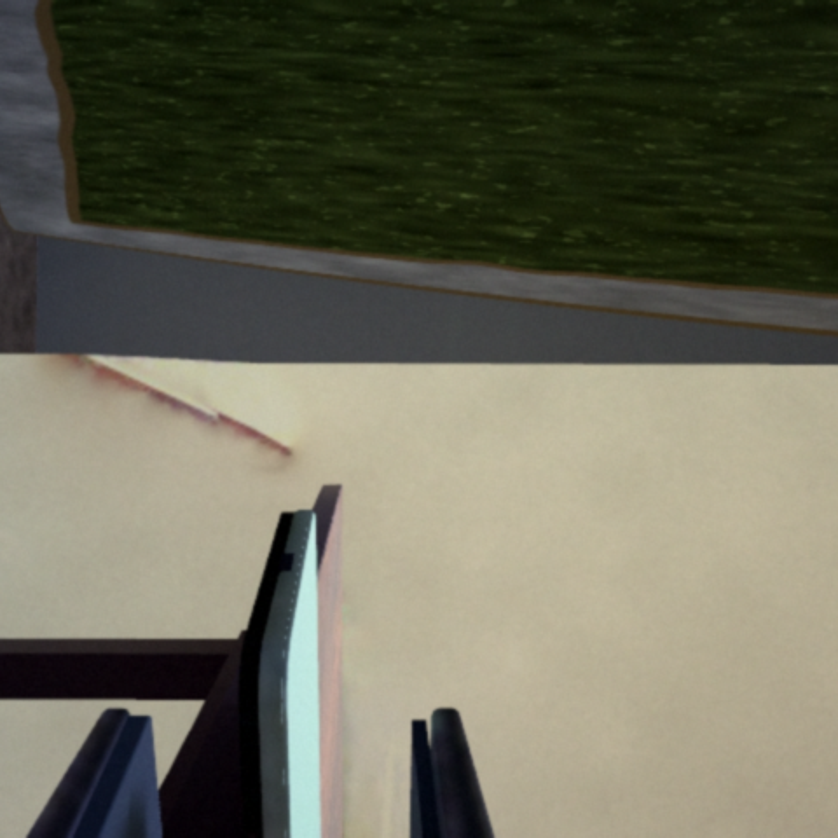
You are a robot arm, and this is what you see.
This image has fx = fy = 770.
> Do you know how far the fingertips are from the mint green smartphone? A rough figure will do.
2 cm
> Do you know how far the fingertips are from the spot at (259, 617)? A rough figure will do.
4 cm
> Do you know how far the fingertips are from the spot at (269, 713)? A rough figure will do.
2 cm
